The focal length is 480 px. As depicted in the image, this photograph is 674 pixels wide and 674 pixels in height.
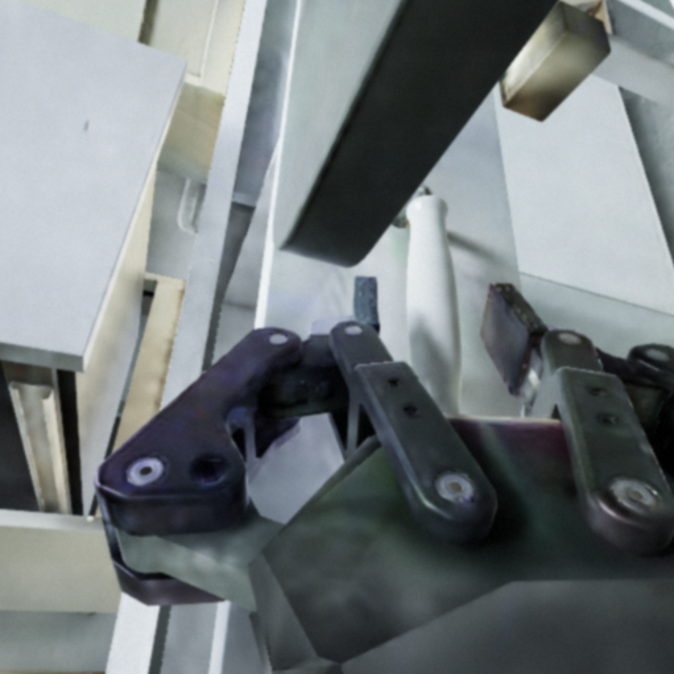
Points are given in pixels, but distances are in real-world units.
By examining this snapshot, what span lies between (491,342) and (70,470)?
43.8 cm

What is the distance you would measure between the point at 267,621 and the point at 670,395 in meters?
0.106

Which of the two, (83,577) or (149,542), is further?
(83,577)

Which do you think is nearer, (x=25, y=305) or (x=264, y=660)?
(x=264, y=660)

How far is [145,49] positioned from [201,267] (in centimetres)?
22.1

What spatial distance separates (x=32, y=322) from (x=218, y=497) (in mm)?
238

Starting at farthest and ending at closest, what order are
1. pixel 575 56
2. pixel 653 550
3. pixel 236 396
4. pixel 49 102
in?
pixel 49 102, pixel 575 56, pixel 236 396, pixel 653 550

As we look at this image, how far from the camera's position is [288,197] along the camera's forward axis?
3.93 inches

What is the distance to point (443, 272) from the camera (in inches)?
6.87

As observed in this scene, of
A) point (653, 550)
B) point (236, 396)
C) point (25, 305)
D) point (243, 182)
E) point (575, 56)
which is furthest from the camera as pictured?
point (243, 182)

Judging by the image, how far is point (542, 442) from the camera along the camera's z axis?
0.297 ft

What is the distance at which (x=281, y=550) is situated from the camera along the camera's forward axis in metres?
0.068

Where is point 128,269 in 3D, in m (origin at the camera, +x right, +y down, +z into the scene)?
(-0.215, -0.070, 0.491)

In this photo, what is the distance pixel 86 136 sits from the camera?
14.29 inches

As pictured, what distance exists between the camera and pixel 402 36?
0.191ft

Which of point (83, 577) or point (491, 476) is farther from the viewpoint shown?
point (83, 577)

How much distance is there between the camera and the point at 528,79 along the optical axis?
226mm

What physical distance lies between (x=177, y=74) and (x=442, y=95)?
0.489m

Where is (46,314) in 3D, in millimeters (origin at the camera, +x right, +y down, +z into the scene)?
(-161, -13, 263)

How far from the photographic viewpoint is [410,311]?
17.3cm

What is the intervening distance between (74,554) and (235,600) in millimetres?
588

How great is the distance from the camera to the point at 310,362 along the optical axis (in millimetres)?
116

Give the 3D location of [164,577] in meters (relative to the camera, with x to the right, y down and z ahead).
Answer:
(-0.029, 0.040, 0.080)
